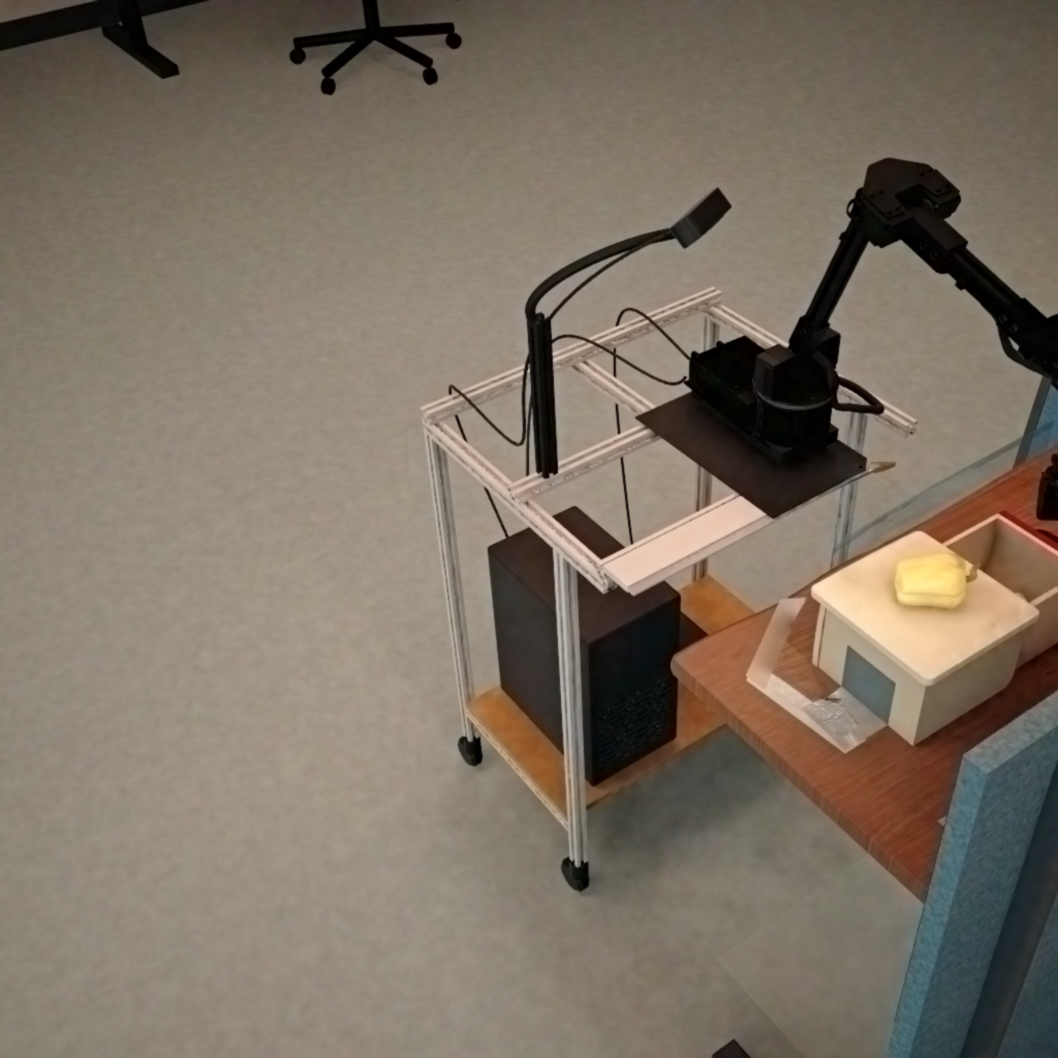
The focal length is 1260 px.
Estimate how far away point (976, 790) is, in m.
0.802
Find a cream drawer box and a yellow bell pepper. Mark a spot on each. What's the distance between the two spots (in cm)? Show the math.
Cream drawer box: at (981, 649), depth ≈ 113.9 cm
Yellow bell pepper: at (948, 581), depth ≈ 115.2 cm
Offset in the image plane ≈ 6.6 cm
Depth offset = 115.2 - 113.9 = 1.3 cm
Total distance = sqrt(offset in the image plane^2 + depth offset^2) = sqrt(6.6^2 + 1.3^2) = 6.7 cm
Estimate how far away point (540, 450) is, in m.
1.501
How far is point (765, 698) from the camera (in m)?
1.242
